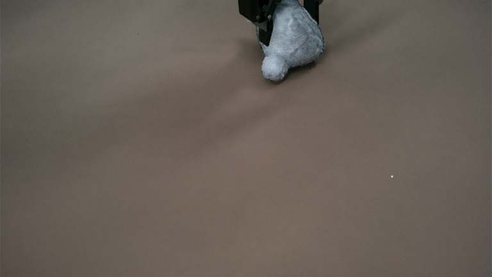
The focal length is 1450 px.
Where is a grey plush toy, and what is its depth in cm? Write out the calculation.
Pixel: (289, 29)
Endpoints: (262, 51), (315, 20)
Size in pixels = √((315 - 262)² + (51 - 20)²) = 61 px
True size ≈ 7.6 cm
Depth = focal length × true size / size in pixels = 1450 × 7.6 / 61 = 180.7 cm
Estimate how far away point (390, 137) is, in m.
1.68
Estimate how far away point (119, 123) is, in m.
1.72
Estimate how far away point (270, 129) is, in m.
1.70
